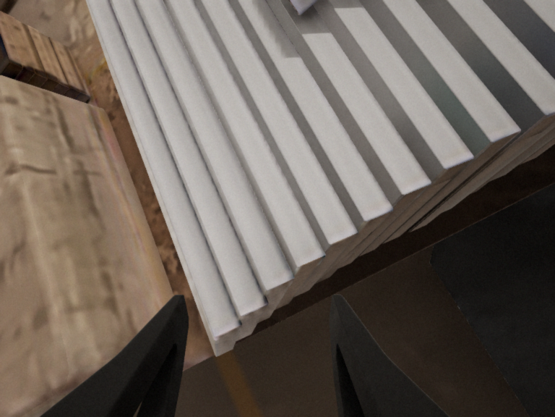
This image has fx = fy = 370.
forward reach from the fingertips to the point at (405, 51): 7.8cm
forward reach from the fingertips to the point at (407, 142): 5.3cm
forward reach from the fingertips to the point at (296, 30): 10.5cm
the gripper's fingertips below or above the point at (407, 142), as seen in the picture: below
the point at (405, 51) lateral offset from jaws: right by 5.9cm
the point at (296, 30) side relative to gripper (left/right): right
